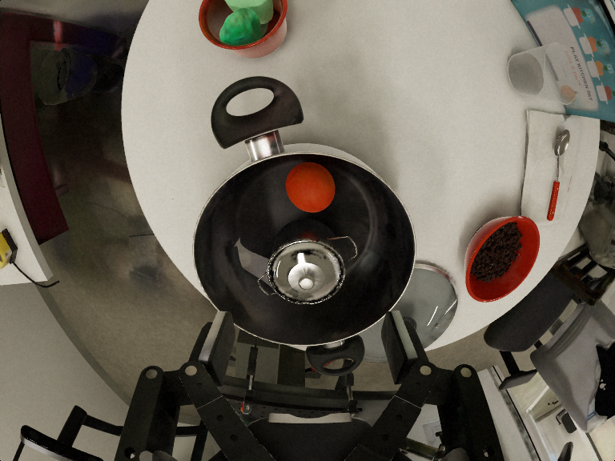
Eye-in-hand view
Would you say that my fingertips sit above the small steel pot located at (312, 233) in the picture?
No.

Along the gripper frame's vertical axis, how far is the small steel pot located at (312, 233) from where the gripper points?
The gripper's vertical error to the small steel pot located at (312, 233), expressed in its own frame, is 2.9 centimetres down.

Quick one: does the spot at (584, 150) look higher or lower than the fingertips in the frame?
In the frame, the spot at (584, 150) appears higher than the fingertips.

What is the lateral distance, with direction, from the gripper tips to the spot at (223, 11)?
Seen from the wrist camera, the spot at (223, 11) is offset from the fingertips by 9.9 centimetres to the left.

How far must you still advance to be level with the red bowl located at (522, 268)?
In the gripper's forward direction, the gap from the tips to the red bowl located at (522, 268) measures 18.3 centimetres.

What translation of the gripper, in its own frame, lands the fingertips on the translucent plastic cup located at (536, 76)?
In the tool frame, the offset from the fingertips to the translucent plastic cup located at (536, 76) is 29.6 centimetres to the right, 20.0 centimetres up and 15.5 centimetres forward.

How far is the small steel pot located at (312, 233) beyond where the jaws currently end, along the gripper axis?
The approach-axis offset between the TCP and the small steel pot located at (312, 233) is 16.6 centimetres.

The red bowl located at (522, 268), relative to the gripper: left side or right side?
With the gripper as reference, the red bowl located at (522, 268) sits to the right.

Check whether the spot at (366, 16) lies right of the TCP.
yes

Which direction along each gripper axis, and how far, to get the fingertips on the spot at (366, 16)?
Measured from the fingertips in gripper coordinates, the spot at (366, 16) lies 7.4 centimetres to the right, 24.7 centimetres up and 22.4 centimetres forward.

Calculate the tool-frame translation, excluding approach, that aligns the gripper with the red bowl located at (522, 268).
The in-plane displacement from the gripper axis to the red bowl located at (522, 268) amounts to 38.6 centimetres to the right and 10.8 centimetres down.

